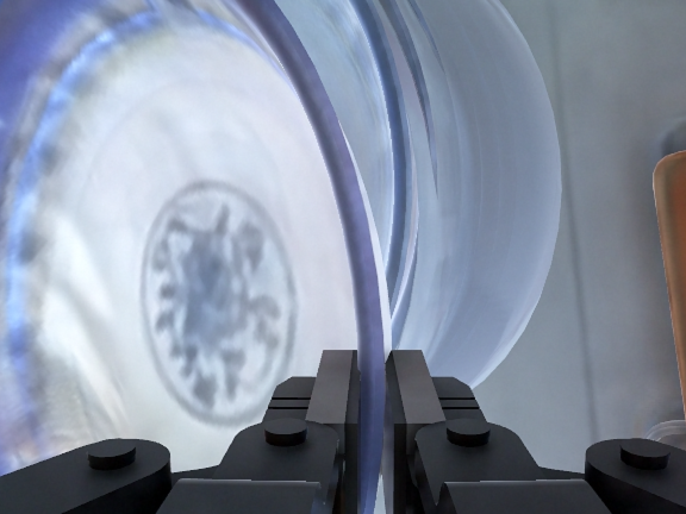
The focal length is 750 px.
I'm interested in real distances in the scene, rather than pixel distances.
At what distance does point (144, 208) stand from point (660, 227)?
0.508ft

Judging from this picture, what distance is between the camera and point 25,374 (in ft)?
0.760

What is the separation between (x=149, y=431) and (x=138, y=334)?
0.092 feet

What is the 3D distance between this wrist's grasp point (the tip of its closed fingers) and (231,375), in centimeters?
7.8

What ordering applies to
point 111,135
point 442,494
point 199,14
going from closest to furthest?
point 442,494, point 199,14, point 111,135

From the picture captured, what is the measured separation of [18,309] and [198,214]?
7.5cm

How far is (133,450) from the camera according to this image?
8.0 centimetres

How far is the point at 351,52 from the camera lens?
21.8 cm

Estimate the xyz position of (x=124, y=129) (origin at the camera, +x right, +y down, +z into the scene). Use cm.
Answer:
(-6.0, -3.5, 20.7)

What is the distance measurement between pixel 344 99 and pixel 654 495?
17.7 centimetres

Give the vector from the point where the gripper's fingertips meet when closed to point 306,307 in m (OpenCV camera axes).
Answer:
(-0.013, -0.015, 0.049)

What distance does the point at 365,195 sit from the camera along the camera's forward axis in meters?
0.125

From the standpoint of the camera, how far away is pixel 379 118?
21.2 centimetres

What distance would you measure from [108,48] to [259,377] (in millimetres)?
91

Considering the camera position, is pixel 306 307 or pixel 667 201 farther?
pixel 667 201

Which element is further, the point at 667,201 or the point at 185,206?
the point at 667,201

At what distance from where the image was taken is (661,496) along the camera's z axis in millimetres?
71

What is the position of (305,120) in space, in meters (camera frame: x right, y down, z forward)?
(-0.007, -0.027, 0.148)

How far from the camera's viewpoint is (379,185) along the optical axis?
0.220 meters

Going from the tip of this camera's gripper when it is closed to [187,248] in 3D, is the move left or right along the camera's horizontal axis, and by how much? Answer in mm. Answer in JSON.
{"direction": "left", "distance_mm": 47}

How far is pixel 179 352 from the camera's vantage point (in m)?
0.209

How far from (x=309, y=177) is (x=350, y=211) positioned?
0.167 ft

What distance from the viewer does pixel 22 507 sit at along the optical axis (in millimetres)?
70

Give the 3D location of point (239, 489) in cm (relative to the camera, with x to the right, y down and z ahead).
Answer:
(-0.9, 1.9, 6.2)

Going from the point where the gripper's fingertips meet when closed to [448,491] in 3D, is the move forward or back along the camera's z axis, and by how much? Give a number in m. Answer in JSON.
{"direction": "back", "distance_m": 0.062}

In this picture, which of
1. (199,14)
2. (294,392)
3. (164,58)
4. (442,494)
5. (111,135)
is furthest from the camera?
(111,135)
